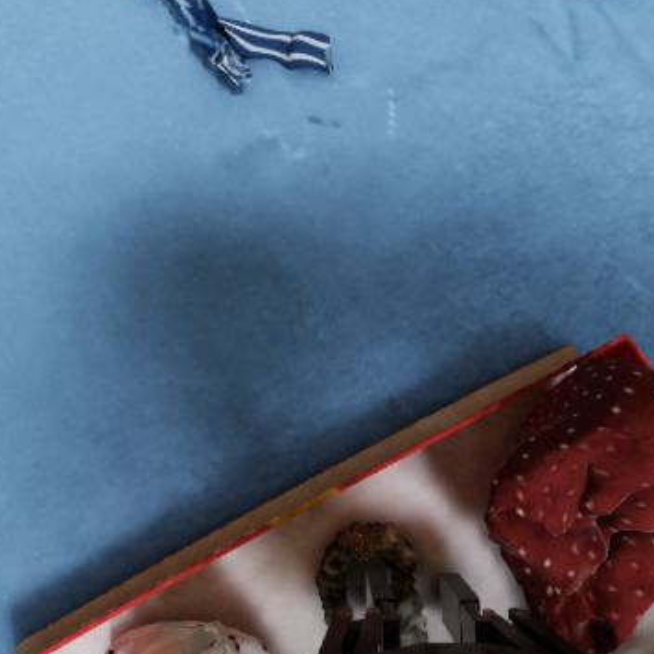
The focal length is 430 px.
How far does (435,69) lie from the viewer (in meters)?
0.259

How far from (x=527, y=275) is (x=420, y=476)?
11.5 centimetres

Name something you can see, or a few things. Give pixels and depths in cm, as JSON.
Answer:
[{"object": "red polka dot scrunchie", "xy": [608, 496], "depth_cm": 13.9}, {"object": "mottled hair tie", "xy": [365, 542], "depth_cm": 17.4}]

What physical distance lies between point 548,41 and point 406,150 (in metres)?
0.119

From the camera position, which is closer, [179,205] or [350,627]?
[350,627]

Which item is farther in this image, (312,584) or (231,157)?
(231,157)

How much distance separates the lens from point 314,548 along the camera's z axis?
18.2 centimetres

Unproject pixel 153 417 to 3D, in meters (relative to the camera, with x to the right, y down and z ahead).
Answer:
(-0.083, 0.042, 0.198)

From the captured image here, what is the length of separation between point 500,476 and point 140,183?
22.2cm

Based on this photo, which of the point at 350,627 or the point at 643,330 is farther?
the point at 643,330

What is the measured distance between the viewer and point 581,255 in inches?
9.24

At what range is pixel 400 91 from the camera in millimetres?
254

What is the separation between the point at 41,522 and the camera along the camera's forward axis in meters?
0.180

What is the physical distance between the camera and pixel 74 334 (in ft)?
0.673

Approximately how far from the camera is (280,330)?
209 mm

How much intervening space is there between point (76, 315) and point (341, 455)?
147 mm

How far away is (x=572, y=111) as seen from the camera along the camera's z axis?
0.261m

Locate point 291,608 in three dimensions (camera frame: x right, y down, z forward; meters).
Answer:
(-0.016, 0.112, 0.176)
